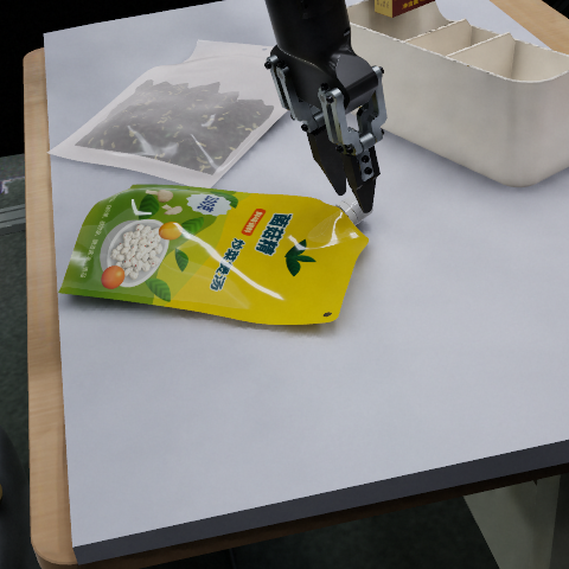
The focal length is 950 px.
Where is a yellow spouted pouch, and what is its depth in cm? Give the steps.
Location: (263, 253)
Endpoints: (79, 229), (353, 270)
Apparent size = √((353 - 79)² + (270 - 229)²) = 277 px
Real size ≈ 20.0 cm
Depth = focal length × real size / apparent size = 950 × 20.0 / 277 = 68.6 cm
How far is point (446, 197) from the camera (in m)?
0.73
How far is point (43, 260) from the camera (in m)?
0.77
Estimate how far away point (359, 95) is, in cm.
60.4
